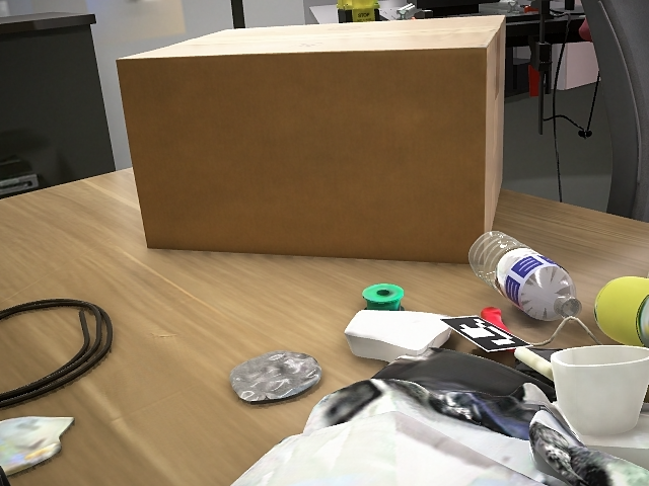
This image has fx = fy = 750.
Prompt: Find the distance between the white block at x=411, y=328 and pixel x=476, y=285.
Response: 16.5 centimetres

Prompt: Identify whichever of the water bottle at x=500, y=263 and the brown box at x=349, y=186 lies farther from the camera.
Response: the brown box

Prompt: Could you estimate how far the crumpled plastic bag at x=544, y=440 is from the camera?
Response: 44.9 centimetres

